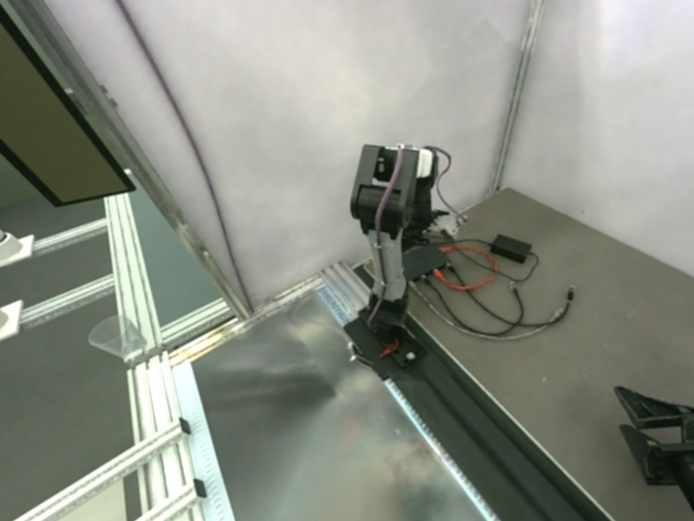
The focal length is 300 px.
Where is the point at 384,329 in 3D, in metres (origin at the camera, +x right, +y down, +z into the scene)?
(0.094, 0.161, 0.683)

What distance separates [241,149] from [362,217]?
31.8cm

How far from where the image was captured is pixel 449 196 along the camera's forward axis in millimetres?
1074

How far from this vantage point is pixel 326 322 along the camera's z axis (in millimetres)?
814

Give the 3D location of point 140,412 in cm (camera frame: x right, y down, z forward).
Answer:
(-44.6, 33.9, 73.4)

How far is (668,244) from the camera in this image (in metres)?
0.727

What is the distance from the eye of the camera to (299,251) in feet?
2.828

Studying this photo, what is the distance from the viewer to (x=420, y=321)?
76.0 centimetres

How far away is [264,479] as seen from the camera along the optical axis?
1.917ft

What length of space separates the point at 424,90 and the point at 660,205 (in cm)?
73.2

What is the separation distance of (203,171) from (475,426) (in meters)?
0.733

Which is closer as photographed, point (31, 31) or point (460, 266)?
point (31, 31)

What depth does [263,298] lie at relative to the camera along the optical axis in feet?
2.932

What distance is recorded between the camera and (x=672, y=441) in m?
0.476

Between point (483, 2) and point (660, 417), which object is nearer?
point (660, 417)

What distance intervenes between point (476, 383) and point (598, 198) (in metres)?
0.731

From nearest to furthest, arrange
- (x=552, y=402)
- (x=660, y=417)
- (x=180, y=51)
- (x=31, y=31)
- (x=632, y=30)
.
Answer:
(x=660, y=417) → (x=31, y=31) → (x=180, y=51) → (x=552, y=402) → (x=632, y=30)
